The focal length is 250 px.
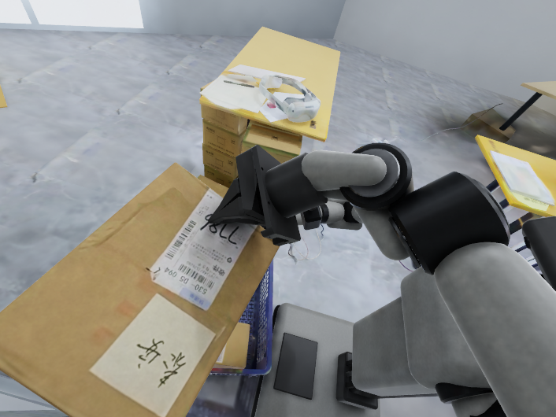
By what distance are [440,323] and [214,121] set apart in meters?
1.291

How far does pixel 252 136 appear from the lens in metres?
1.036

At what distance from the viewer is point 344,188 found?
214mm

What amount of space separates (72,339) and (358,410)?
106.7cm

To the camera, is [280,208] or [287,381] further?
[287,381]

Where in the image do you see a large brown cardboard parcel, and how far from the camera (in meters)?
(152, 286), 0.264 meters

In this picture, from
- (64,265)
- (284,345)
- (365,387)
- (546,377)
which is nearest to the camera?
(546,377)

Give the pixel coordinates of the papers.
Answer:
(520, 172)

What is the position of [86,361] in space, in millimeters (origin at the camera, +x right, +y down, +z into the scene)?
(-173, 138, 223)

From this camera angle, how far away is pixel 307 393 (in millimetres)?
920

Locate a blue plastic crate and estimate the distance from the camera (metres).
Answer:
[251,370], 0.873 metres

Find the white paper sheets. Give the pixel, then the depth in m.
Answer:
(217,88), 1.097 m

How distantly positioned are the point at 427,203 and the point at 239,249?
8.29 inches

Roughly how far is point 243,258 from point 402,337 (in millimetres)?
401

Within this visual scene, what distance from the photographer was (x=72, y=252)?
25.2cm

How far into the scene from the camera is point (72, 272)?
0.246 m

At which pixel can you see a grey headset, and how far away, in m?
[310, 106], 1.018 m

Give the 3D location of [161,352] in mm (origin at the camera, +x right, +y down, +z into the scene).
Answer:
(-115, 141, 244)

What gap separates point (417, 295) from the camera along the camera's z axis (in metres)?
0.449

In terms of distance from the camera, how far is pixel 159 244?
283 millimetres

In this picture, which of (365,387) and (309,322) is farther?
(309,322)

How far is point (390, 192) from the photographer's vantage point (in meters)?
0.195
